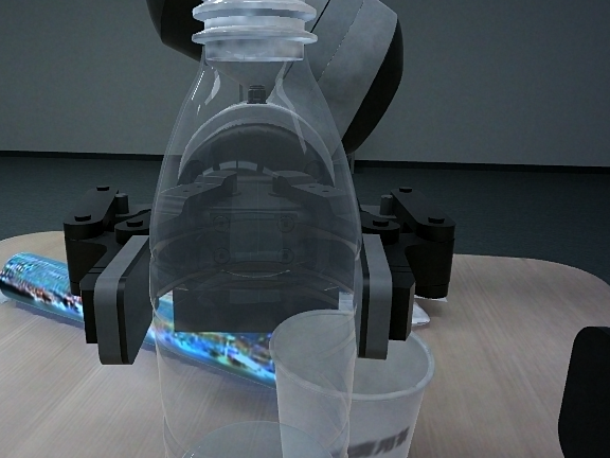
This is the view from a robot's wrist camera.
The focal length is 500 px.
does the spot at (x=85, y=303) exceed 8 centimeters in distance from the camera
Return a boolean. true
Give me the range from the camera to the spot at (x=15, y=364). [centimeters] 33.6 centimeters
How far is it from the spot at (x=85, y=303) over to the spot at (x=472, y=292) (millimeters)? 437 millimeters
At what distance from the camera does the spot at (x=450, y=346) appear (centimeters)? 38.9 centimeters
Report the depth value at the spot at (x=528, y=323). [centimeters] 43.1 centimeters
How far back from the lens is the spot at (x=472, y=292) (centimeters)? 49.2 centimeters
